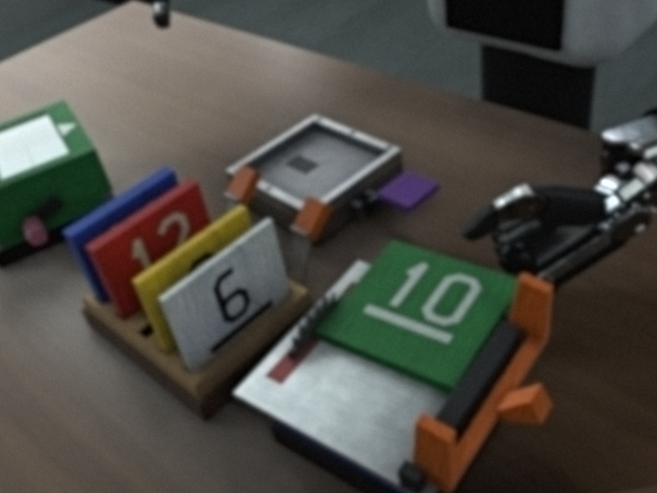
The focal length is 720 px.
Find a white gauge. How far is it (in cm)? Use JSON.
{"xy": [199, 303], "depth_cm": 55.4}
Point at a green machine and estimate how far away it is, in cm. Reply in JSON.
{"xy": [37, 199], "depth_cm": 76.3}
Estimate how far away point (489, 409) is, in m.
0.450
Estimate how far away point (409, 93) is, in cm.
94.1
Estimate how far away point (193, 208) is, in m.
0.646
